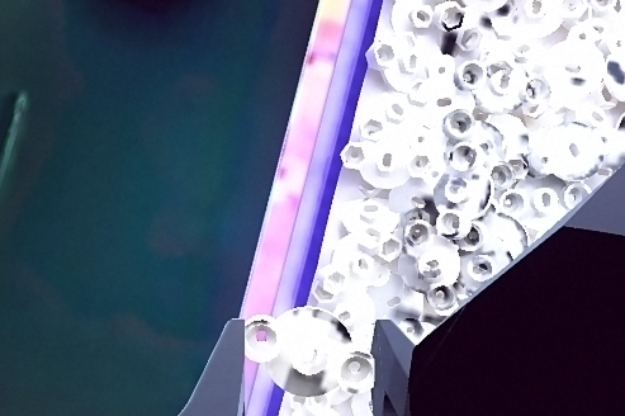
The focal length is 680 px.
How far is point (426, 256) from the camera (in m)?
0.204
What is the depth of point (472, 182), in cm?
19.9
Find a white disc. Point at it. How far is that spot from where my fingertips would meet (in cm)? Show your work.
Where the fingertips would meet: at (308, 340), depth ≈ 13.7 cm
White disc: at (282, 330), depth ≈ 13.8 cm
Forward = object depth - fingertip depth = 13.8 - 13.7 = 0.1 cm
Right of the fingertips ≈ -0.5 cm
Down from the fingertips ≈ -0.2 cm
Distance = sqrt(forward^2 + right^2 + down^2) = sqrt(0.1^2 + (-0.5)^2 + (-0.2)^2) = 0.5 cm
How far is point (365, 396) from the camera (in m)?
0.214
